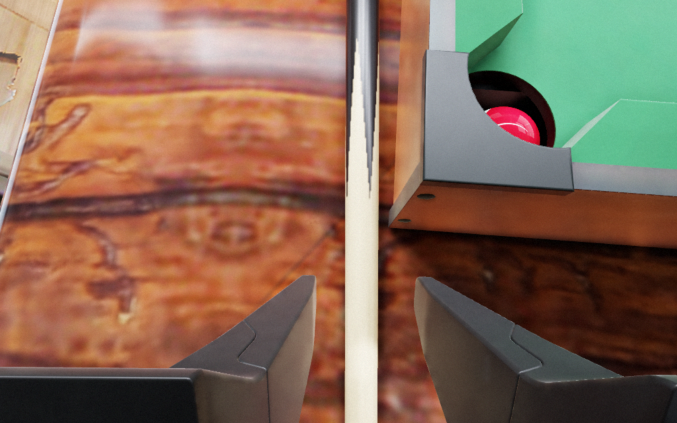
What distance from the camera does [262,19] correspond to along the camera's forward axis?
0.622 feet

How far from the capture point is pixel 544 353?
0.203ft

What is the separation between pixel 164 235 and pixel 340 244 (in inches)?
3.11

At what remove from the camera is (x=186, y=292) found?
158 mm

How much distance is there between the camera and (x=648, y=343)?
6.06 inches

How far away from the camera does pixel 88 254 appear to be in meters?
0.161

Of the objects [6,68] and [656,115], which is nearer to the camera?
[656,115]

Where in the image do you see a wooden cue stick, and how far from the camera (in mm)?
(358, 51), 168 mm

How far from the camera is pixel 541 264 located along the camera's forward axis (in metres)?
0.161

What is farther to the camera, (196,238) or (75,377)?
(196,238)

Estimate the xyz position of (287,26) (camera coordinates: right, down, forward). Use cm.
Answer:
(-2.6, -9.6, 18.9)

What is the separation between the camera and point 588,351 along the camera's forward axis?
15.3 centimetres

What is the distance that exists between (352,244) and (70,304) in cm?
12.3

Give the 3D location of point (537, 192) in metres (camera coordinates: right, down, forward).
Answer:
(0.053, -0.005, 0.097)

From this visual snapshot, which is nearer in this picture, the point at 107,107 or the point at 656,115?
the point at 656,115

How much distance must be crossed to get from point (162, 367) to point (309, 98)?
0.448 feet

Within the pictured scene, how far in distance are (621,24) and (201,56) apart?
177 mm

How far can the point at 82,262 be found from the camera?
160 mm
